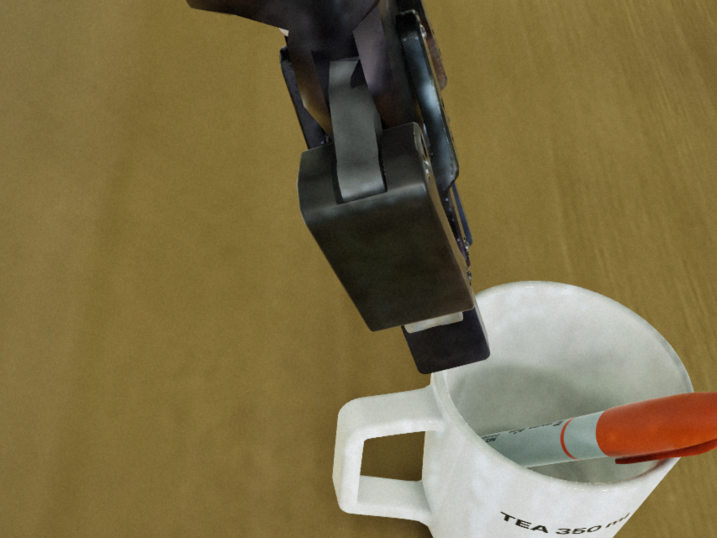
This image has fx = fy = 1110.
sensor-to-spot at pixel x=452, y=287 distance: 10 in.
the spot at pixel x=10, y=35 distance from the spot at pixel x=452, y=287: 18 in.
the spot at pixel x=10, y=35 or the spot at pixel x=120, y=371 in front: The spot at pixel x=120, y=371.
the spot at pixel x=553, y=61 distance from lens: 27 in.
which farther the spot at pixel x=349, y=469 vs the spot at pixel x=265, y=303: The spot at pixel x=265, y=303.
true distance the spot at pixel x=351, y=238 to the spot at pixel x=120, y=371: 11 in.
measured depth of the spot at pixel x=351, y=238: 9 in.
